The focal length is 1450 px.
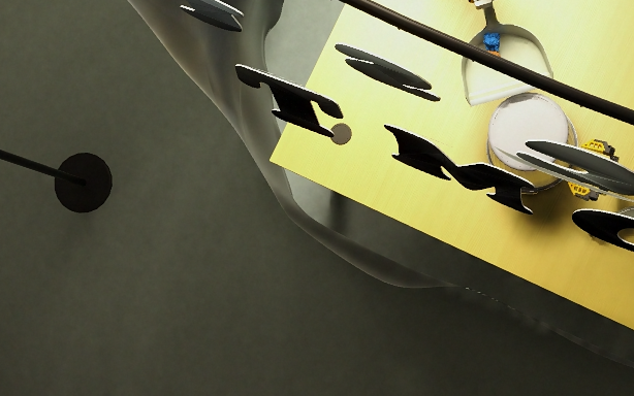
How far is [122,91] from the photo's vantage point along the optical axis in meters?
4.811

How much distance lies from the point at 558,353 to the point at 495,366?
0.198 meters

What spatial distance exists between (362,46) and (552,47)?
19.97 inches

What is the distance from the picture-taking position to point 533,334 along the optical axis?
4471mm

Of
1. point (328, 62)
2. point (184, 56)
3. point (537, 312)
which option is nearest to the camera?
point (184, 56)

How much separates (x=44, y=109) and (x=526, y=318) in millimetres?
1735

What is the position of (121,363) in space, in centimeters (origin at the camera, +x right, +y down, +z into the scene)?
(-63.5, 53.8, 470.9)

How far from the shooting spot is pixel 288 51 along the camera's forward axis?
4718mm

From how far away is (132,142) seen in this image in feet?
15.698

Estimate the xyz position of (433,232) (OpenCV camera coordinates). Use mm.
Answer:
(306, 91, 3820)

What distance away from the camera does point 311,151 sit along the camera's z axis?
390.6 centimetres

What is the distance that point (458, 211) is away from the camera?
3813 millimetres

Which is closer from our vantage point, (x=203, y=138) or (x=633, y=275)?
(x=633, y=275)

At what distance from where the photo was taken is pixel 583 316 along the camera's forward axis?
14.593ft

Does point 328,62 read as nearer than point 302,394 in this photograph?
Yes

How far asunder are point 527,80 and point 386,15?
0.244 metres

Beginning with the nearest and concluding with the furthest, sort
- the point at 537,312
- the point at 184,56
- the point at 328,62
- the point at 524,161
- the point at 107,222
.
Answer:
the point at 524,161 → the point at 184,56 → the point at 328,62 → the point at 537,312 → the point at 107,222

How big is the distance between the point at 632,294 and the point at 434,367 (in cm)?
96.7

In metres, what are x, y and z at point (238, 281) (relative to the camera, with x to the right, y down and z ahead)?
(-0.254, 0.267, 4.666)

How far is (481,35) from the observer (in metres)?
3.516

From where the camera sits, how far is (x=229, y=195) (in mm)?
4703

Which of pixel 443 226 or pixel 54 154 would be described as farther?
pixel 54 154

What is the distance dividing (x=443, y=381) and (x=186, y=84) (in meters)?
1.281
